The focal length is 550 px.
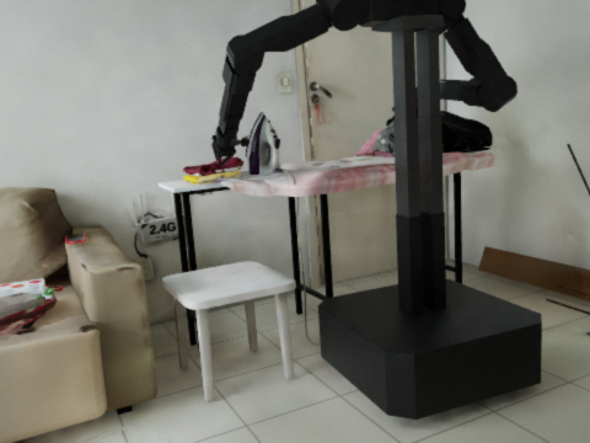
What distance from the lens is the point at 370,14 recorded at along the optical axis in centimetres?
180.1

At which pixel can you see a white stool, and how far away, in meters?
(229, 279), 2.041 meters

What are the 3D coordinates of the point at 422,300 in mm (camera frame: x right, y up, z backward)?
(444, -277, -1926)

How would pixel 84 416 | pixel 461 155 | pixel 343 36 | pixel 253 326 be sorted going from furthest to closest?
pixel 343 36 → pixel 461 155 → pixel 253 326 → pixel 84 416

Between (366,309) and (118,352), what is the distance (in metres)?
0.882

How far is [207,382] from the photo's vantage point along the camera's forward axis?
1.898m

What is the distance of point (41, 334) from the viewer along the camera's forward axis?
1631mm

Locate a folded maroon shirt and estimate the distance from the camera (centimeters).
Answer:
[232,163], 220.9 centimeters

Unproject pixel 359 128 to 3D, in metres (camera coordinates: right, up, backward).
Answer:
(0.368, 0.530, -3.136)

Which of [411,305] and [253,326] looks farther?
[253,326]

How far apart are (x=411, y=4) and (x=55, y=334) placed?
155.5cm

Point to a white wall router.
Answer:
[166,229]

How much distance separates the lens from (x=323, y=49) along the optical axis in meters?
2.967

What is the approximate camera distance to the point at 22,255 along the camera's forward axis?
207.0cm

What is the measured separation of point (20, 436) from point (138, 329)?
1.495 feet

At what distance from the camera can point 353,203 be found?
3.184 meters

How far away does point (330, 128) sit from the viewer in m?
3.048

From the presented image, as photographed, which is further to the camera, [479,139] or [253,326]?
[479,139]

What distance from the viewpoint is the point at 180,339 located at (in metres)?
2.152

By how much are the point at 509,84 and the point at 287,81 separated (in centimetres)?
123.7
